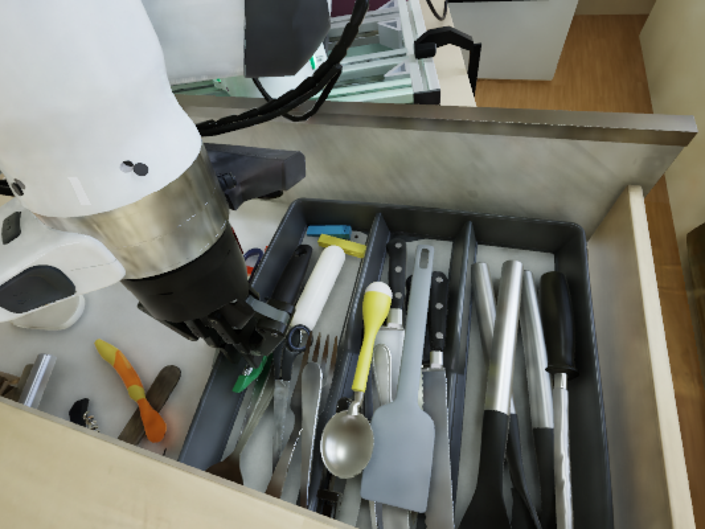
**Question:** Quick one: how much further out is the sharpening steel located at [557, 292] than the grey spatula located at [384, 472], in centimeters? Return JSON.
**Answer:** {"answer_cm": 5.0}

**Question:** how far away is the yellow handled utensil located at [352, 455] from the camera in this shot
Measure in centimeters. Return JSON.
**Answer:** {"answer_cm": 31.0}

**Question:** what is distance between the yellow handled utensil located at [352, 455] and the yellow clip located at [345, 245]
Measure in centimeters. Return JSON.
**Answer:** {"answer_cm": 23.0}

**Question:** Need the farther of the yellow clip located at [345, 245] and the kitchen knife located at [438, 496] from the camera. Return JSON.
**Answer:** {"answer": "yellow clip"}

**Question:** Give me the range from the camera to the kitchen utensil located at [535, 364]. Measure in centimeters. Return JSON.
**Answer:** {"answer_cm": 32.3}

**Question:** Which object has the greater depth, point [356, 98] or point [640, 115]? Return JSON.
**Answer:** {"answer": "point [356, 98]"}

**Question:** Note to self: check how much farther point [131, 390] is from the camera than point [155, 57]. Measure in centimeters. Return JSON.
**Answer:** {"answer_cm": 24.2}

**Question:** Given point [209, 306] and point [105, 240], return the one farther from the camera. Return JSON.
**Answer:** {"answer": "point [209, 306]"}

